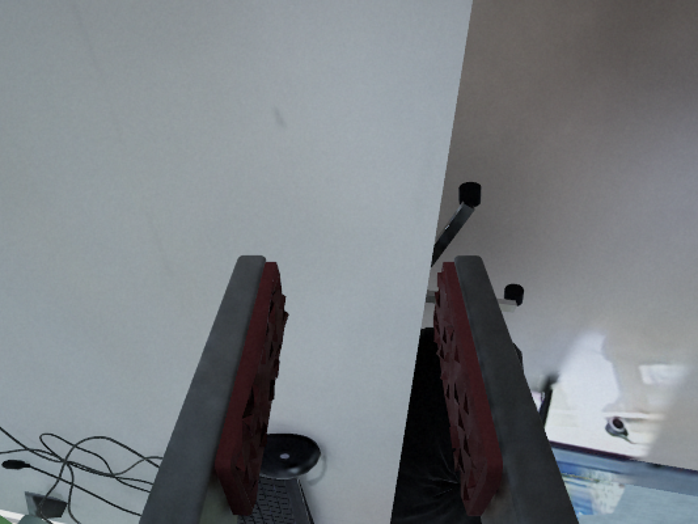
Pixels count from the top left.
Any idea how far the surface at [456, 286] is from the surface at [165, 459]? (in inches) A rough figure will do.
I'd say 2 inches.
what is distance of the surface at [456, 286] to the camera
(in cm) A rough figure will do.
Maybe 8 centimeters.
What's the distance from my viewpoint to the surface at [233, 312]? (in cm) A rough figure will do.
It's roughly 7 centimeters from the lens.
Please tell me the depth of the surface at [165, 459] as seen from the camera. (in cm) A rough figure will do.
Looks like 6 centimeters.
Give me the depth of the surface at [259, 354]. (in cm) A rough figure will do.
Its depth is about 7 centimeters.
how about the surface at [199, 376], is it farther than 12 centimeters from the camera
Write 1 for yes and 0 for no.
0
